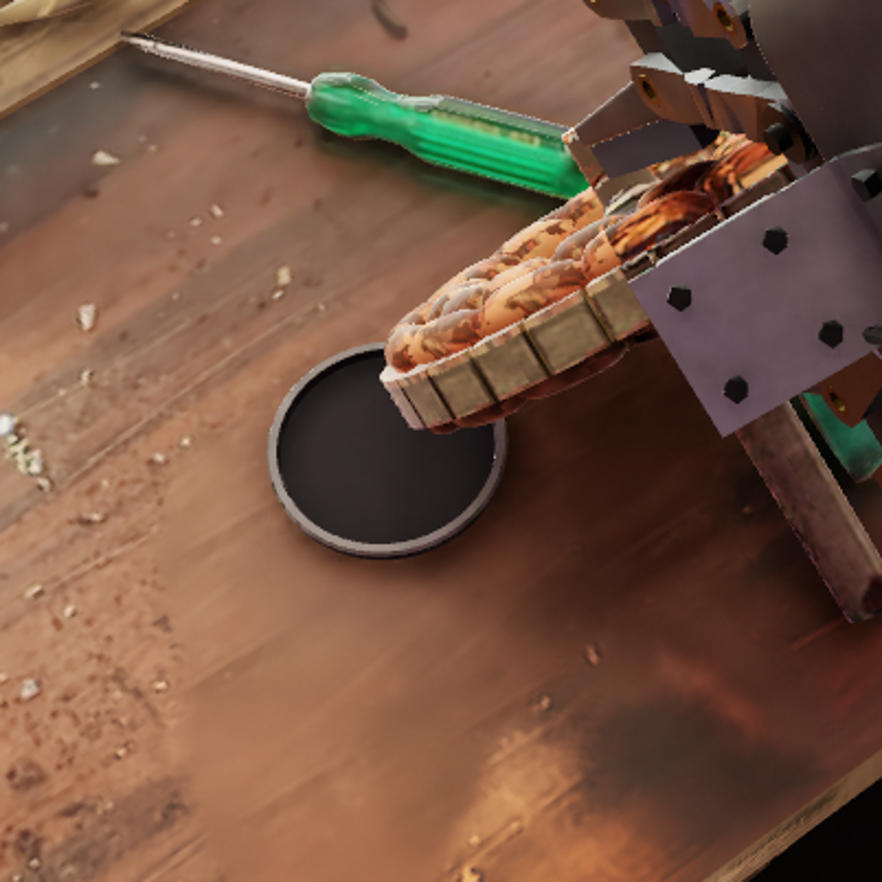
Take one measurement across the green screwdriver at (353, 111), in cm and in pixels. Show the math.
True size ≈ 1.5 cm
Edges: (347, 137), (363, 76)
Size in pixels = sqrt((363 - 347)^2 + (137 - 76)^2) = 63 px
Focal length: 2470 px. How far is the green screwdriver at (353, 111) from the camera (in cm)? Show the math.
Depth = focal length * true size / size in pixels = 2470 * 1.5 / 63 = 58.8 cm
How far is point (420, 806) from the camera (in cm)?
53.6
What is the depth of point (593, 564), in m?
0.56
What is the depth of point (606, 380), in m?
0.58
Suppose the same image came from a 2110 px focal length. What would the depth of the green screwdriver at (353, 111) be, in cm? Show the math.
Depth = focal length * true size / size in pixels = 2110 * 1.5 / 63 = 50.2 cm
